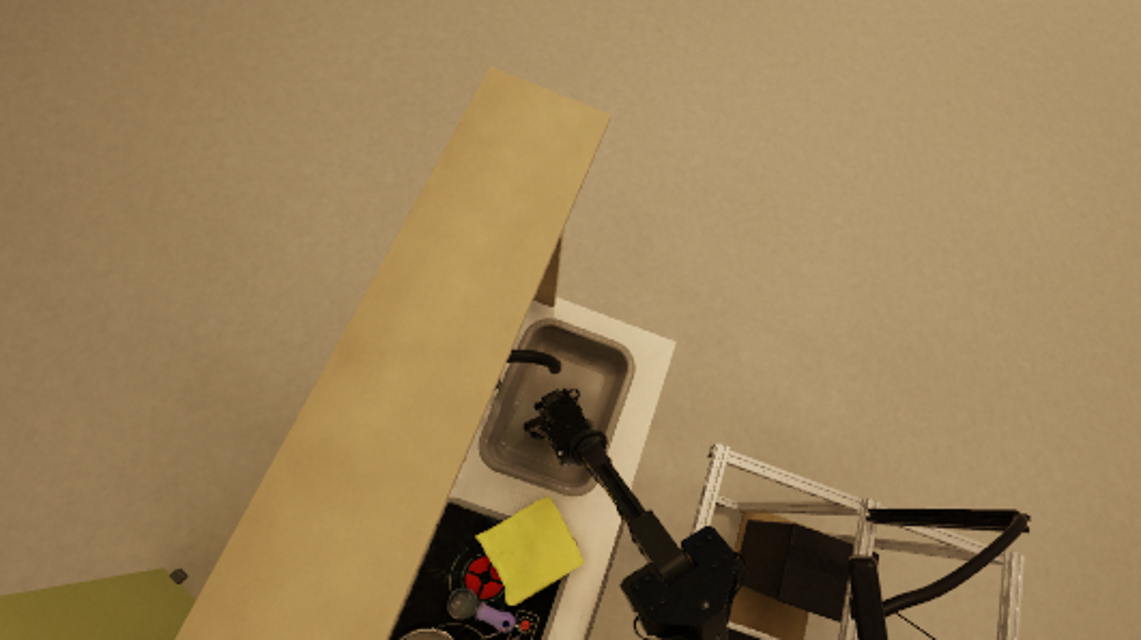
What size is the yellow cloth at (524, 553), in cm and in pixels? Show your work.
Physical size ≈ 10.7 cm
Edge pixels: (496, 570), (568, 528)
Size in the image = sqrt((568 - 496)^2 + (570 - 528)^2) = 83 px
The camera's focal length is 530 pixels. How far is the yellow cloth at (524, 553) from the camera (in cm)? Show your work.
Distance = focal length * physical size / size in the image = 530 * 10.7 / 83 = 68.3 cm
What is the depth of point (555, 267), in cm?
69.3
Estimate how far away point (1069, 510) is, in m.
1.64
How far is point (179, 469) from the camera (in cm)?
128.0
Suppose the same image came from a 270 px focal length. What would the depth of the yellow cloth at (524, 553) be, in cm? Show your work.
Distance = focal length * physical size / size in the image = 270 * 10.7 / 83 = 34.8 cm
